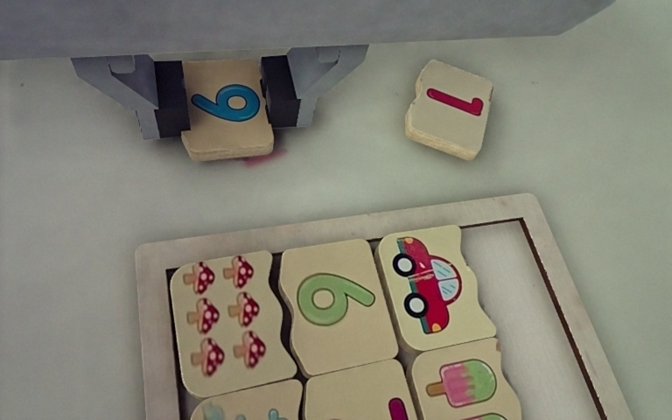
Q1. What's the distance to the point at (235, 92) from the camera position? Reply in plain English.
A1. It's 16.8 centimeters away.

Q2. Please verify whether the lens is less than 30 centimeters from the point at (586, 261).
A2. yes

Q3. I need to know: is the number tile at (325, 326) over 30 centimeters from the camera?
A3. no

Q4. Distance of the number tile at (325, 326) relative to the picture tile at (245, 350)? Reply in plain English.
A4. Around 2.2 centimeters.

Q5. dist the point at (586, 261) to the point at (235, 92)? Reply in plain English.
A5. Around 13.0 centimeters.

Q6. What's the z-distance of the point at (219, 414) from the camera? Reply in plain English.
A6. Looks like 12.4 centimeters.

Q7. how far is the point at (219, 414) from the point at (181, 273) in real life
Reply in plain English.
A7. Straight line: 3.8 centimeters.

